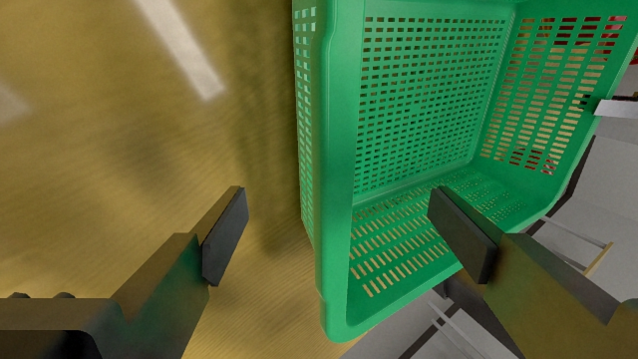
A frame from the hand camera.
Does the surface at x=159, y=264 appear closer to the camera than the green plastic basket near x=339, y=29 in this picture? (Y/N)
Y.
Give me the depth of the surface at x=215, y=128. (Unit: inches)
7.4 inches.
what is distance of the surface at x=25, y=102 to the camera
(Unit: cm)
13.5 centimetres.
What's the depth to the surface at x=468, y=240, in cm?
8.8 centimetres.
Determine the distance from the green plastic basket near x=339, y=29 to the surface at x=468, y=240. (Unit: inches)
3.3 inches.
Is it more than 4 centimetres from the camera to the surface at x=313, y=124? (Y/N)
Y.
